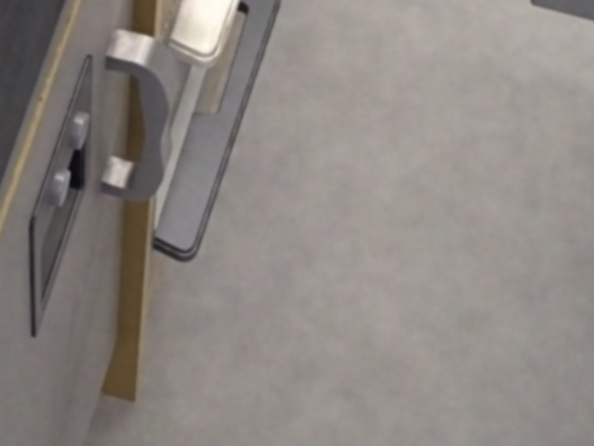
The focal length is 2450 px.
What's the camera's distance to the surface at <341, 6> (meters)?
2.12 m from the camera.
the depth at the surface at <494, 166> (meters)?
It's 2.06 m away.
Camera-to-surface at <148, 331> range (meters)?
I'd say 1.97 m.
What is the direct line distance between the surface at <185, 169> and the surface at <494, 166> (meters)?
My estimate is 0.35 m.
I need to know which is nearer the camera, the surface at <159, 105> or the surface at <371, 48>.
The surface at <159, 105>.
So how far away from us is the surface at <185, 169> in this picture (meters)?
Estimated at 1.82 m.
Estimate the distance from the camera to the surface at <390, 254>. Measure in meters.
That's 2.02 m.
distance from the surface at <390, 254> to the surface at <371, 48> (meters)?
Roughly 0.20 m in a straight line.
